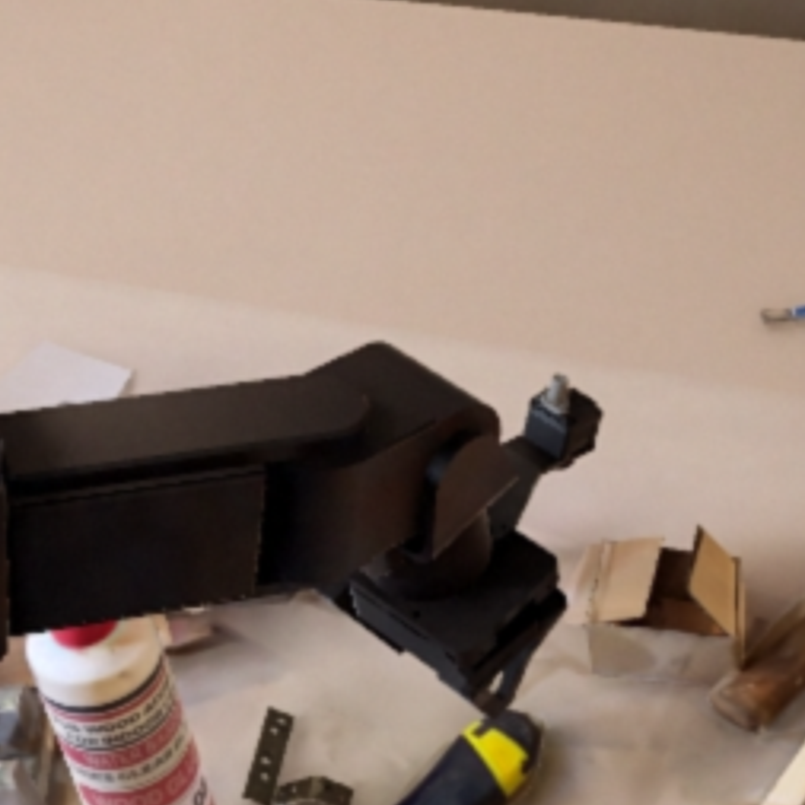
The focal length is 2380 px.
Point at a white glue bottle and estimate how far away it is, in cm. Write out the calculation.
Location: (93, 704)
Endpoints: (73, 782), (193, 742)
Size in pixels = sqrt((193 - 73)^2 + (782 - 742)^2) = 126 px
Physical size: about 6.1 cm
Distance from the camera = focal length * physical size / size in pixels = 2380 * 6.1 / 126 = 115.2 cm
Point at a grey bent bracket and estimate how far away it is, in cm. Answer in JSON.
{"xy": [259, 790], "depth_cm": 124.2}
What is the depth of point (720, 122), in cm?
161.2
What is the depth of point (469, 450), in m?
0.956
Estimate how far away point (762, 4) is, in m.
2.259
